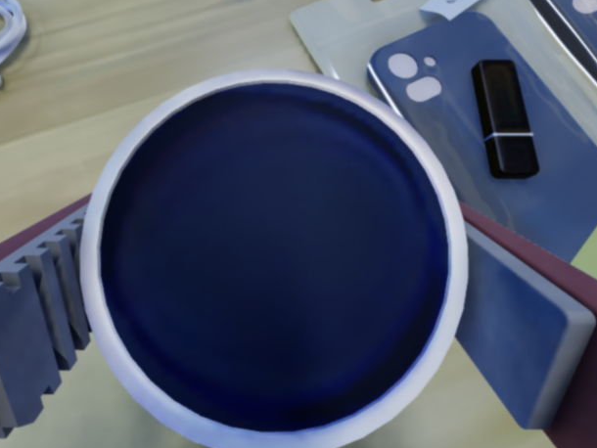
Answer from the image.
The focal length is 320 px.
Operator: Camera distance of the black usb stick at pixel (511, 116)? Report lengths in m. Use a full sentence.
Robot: In this image, the depth of the black usb stick at pixel (511, 116) is roughly 0.149 metres.
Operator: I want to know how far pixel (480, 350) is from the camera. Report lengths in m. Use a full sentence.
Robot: From the viewpoint of this photo, pixel (480, 350) is 0.053 metres away.
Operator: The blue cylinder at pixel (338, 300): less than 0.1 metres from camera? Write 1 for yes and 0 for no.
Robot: 1
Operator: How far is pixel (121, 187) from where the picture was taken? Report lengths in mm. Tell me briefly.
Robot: Pixel (121, 187) appears at a camera distance of 50 millimetres.
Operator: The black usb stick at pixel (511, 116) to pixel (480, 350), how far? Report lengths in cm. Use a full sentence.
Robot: From the black usb stick at pixel (511, 116) to pixel (480, 350) it is 13.6 centimetres.
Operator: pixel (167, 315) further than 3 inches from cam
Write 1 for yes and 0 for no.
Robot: 0
